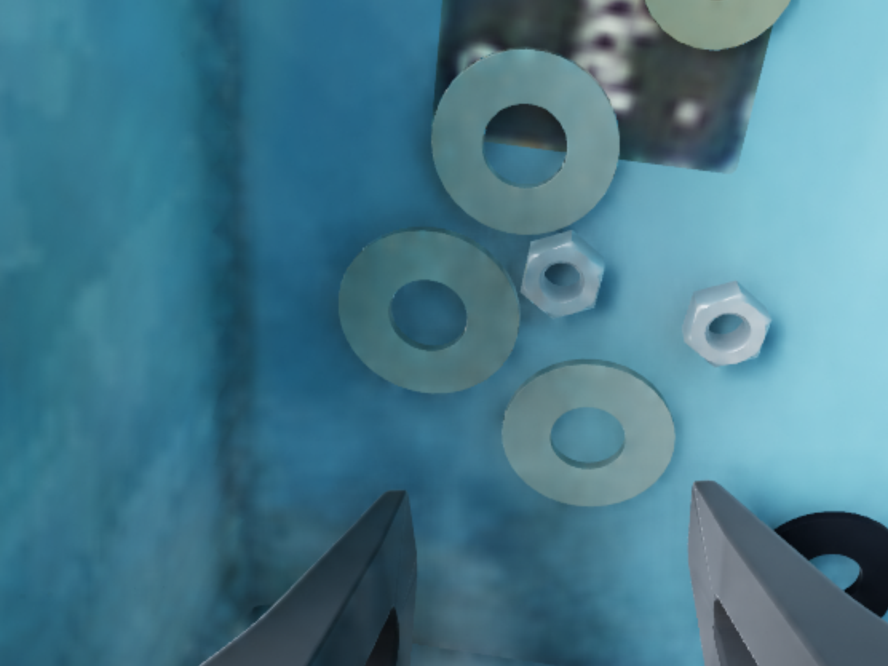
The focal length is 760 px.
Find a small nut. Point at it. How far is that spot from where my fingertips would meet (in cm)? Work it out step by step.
Where the fingertips would meet: at (550, 521), depth ≈ 10.5 cm
Small nut: at (706, 301), depth ≈ 9.9 cm
Forward = object depth − fingertip depth = 9.9 − 10.5 = -0.6 cm
Right of the fingertips ≈ 2.0 cm
Down from the fingertips ≈ -3.0 cm
Total distance = √(forward² + right² + down²) = √((-0.6)² + 2.0² + (-3.0)²) = 3.7 cm
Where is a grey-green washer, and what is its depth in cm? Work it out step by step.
Location: (553, 208)
Opposite edges: (459, 75), (592, 207)
Size in pixels = √((592 − 459)² + (207 − 75)²) = 187 px
Actual size ≈ 2.3 cm
Distance = focal length × actual size / size in pixels = 760 × 2.3 / 187 = 9.3 cm
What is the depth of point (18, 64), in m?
0.065
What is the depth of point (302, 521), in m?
0.127
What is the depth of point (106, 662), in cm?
9.8
